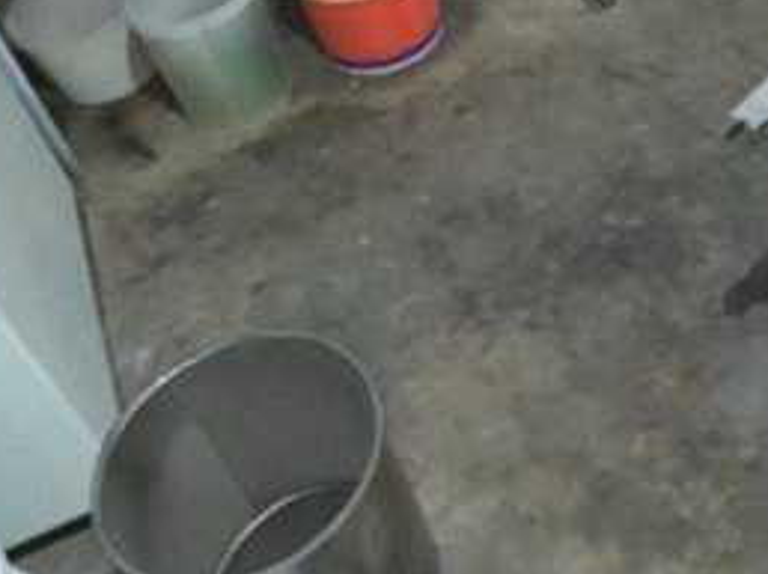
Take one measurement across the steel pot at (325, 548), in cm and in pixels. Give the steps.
True size ~ 38.8 cm
Edges: (119, 566), (398, 458)
Size in the image = sqrt((398 - 119)**2 + (566 - 458)**2) = 299 px
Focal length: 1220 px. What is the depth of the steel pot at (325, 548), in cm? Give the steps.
Depth = focal length * true size / size in the image = 1220 * 38.8 / 299 = 158.3 cm
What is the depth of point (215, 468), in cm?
192.4
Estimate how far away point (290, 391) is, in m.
1.883
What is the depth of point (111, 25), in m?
2.812
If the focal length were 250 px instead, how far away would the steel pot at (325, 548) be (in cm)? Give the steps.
Depth = focal length * true size / size in the image = 250 * 38.8 / 299 = 32.4 cm
